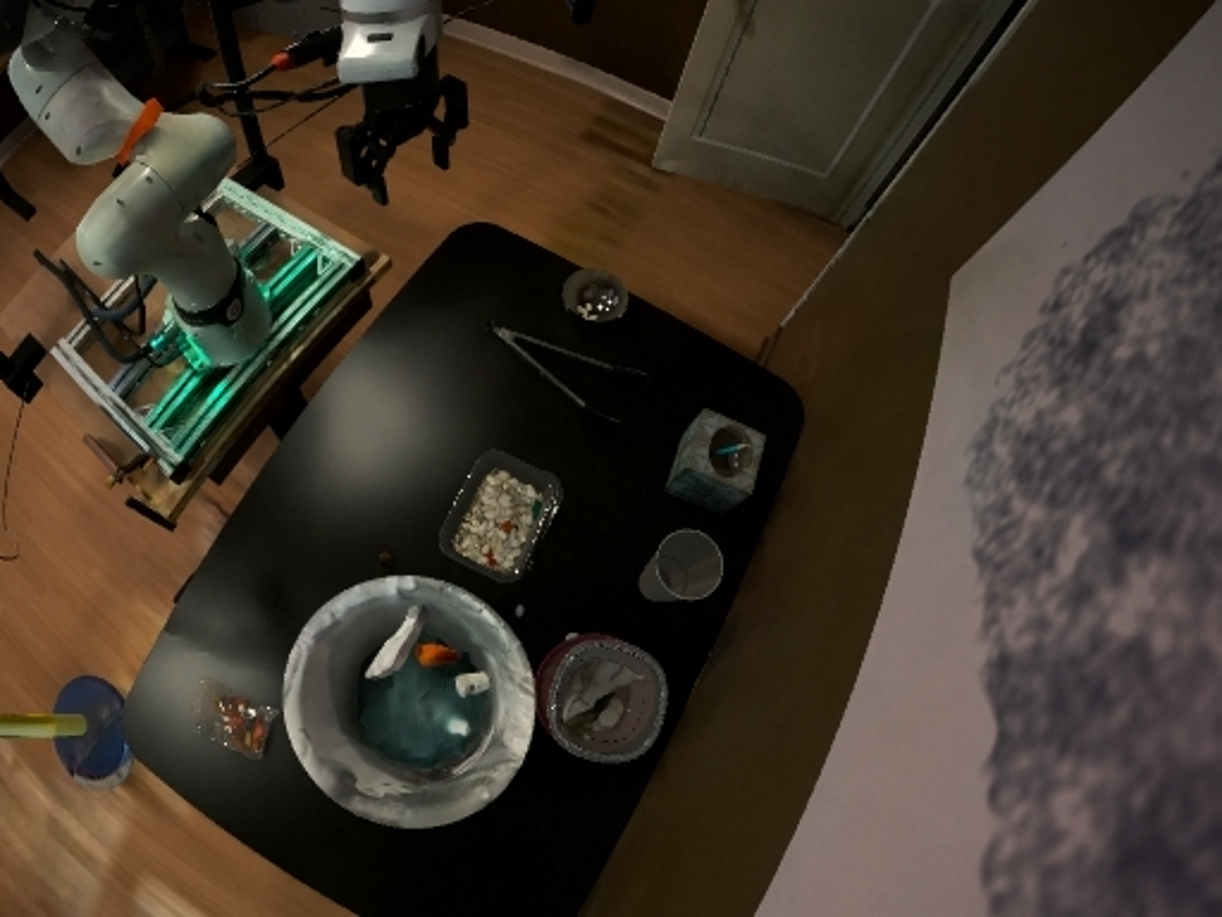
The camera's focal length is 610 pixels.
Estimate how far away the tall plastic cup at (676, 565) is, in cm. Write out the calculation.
Real size ~ 10.7 cm
Edges: (647, 565), (723, 565)
Size in pixels = 723 - 647 = 76 px
Distance from the camera = focal length * real size / size in pixels = 610 * 10.7 / 76 = 85.9 cm
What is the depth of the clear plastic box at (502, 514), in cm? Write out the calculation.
Real size ~ 18.5 cm
Edges: (475, 570), (529, 463)
Size in pixels = sqrt((529 - 475)**2 + (570 - 463)**2) = 120 px
Distance from the camera = focal length * real size / size in pixels = 610 * 18.5 / 120 = 94.0 cm
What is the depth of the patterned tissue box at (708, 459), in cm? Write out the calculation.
Real size ~ 13.6 cm
Edges: (678, 447), (756, 478)
Size in pixels = sqrt((756 - 678)**2 + (478 - 447)**2) = 84 px
Distance from the camera = focal length * real size / size in pixels = 610 * 13.6 / 84 = 98.8 cm
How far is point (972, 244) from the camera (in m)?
0.720
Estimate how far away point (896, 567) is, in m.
0.480
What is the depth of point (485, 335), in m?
1.071
